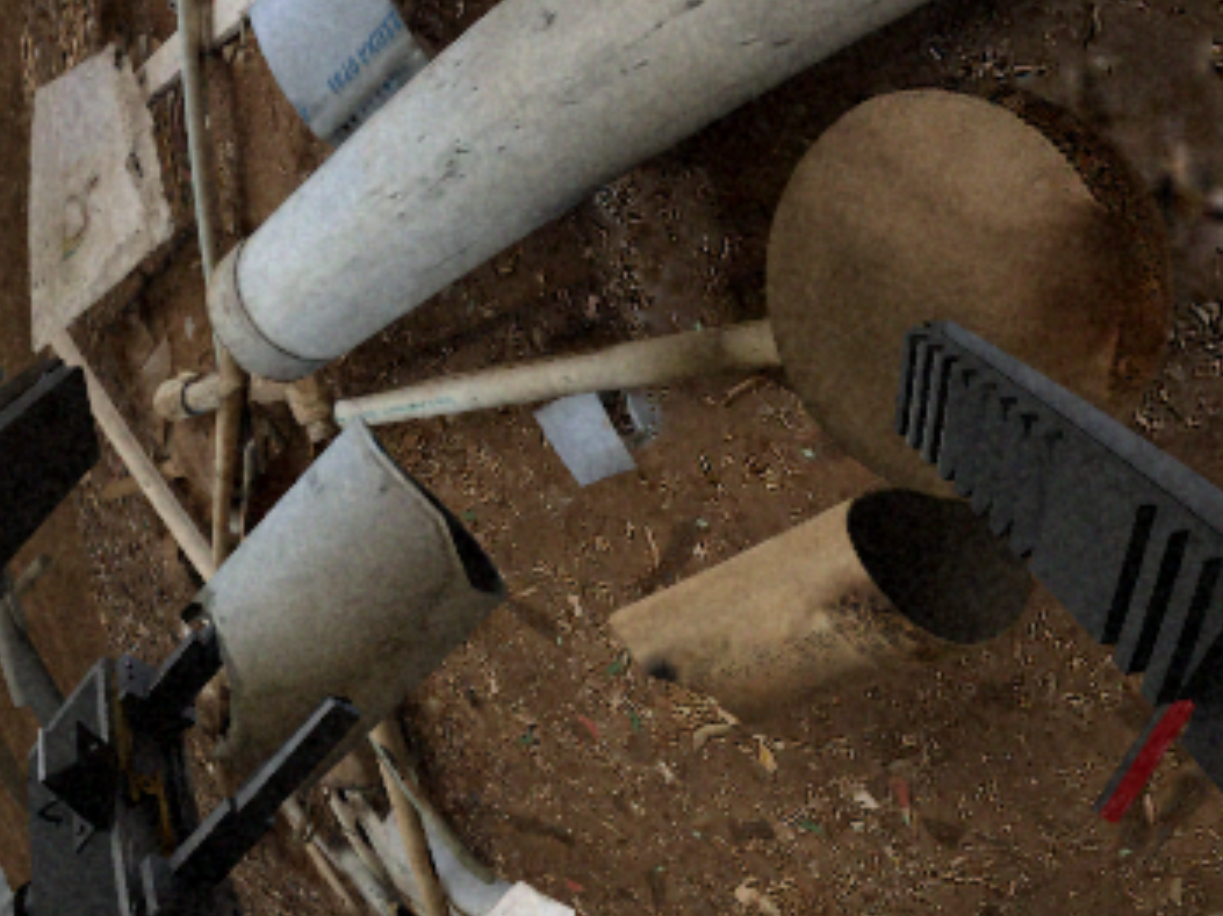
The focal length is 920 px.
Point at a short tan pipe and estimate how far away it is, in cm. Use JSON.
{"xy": [834, 604], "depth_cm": 40.4}
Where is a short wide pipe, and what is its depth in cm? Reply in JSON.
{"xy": [290, 635], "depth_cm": 28.2}
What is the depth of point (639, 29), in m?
0.371
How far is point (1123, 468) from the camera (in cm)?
6.2
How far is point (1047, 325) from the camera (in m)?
0.325
